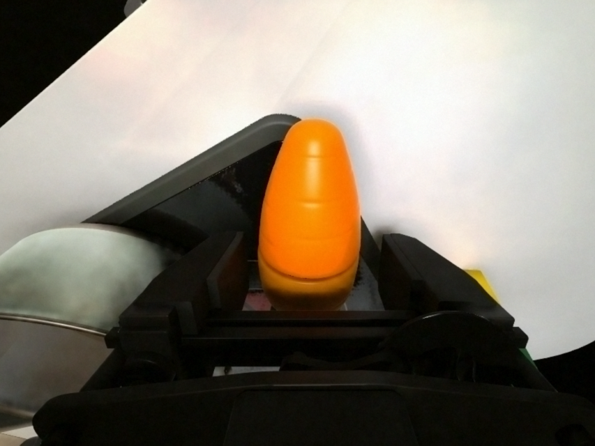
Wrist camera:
* **the spot at (27,389)–the toy carrot at (310,231) distance:** 17.8 cm.
* **the spot at (6,120) → the spot at (31,254) length:** 87.5 cm.
* **depth at the toy carrot at (310,231):** 8.0 cm.
* **the spot at (27,389) camera depth:** 14.8 cm.
